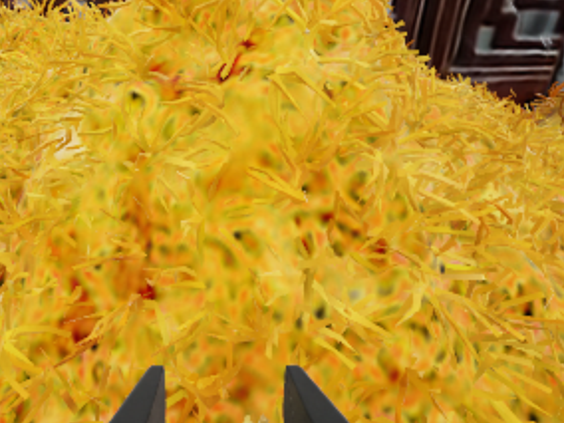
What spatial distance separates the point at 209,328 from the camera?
11.0cm

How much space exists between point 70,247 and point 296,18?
0.343 feet

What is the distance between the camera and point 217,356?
112mm

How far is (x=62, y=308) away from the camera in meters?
0.110

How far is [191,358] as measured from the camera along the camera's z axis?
110mm

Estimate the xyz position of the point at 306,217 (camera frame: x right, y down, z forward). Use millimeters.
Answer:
(5, 1, 118)

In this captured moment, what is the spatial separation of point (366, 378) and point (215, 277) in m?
0.054

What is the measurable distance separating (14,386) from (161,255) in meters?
0.056

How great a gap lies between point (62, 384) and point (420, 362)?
10.7 cm

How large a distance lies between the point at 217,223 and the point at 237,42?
6.3cm

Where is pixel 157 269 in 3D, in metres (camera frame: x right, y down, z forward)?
(-0.038, 0.016, 0.106)

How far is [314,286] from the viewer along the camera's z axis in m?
0.112

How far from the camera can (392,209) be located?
0.125 meters

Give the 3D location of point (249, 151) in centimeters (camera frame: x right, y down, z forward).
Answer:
(-1.2, -1.8, 11.0)

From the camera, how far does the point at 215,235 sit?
4.14 inches

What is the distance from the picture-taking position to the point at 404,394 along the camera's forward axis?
0.122 metres

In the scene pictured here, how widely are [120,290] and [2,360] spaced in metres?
0.039

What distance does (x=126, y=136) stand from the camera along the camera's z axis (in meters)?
0.118
